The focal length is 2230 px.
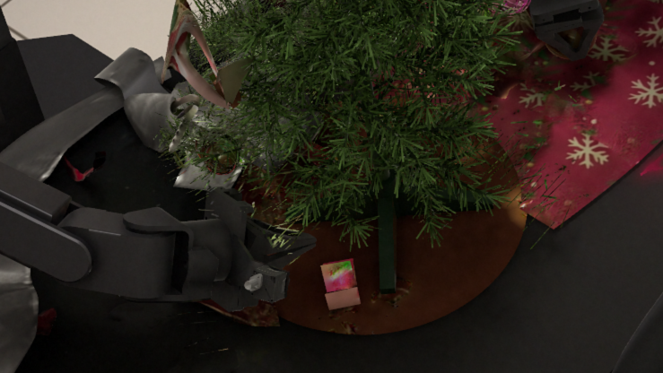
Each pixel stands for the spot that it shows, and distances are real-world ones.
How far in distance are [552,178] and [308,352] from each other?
0.972 feet

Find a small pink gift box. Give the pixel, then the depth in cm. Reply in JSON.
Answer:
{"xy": [337, 276], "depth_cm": 205.6}

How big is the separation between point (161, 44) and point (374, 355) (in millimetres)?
1483

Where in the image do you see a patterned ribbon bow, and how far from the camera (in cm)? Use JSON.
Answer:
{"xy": [178, 58], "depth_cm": 192.1}

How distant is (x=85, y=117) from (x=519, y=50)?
44.9cm

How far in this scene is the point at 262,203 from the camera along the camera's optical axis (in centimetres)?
217.5

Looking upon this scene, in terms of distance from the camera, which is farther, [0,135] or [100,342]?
[0,135]

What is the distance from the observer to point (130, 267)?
1.97 meters

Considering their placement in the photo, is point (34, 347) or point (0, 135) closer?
point (34, 347)

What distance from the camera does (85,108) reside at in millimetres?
2280

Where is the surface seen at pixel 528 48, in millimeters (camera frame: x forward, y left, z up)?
(2176, -193, 135)

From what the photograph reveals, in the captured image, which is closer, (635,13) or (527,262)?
(527,262)

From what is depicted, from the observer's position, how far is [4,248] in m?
1.98

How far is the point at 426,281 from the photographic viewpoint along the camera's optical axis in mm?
2077

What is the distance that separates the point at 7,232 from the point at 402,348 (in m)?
0.37

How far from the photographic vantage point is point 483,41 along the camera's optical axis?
1930 millimetres

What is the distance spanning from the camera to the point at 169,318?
210.2cm

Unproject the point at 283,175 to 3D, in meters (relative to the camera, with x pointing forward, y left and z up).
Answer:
(2.194, 0.048, 0.011)

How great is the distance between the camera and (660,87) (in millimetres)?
2197
